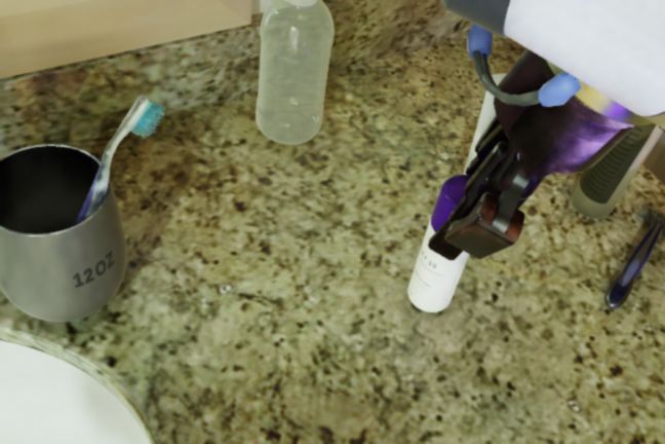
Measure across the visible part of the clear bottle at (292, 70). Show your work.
True span ≈ 5.7 cm
Edges: (259, 69), (327, 73)
Span in the image = √((327 - 259)² + (73 - 69)²) = 68 px
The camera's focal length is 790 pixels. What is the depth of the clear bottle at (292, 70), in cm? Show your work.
Distance from the camera = focal length × true span / span in the image = 790 × 5.7 / 68 = 66.2 cm
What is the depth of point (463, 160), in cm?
74.2
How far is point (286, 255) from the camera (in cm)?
63.6
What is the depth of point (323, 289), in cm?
62.1
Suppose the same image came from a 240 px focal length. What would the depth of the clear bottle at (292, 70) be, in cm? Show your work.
Distance from the camera = focal length × true span / span in the image = 240 × 5.7 / 68 = 20.1 cm
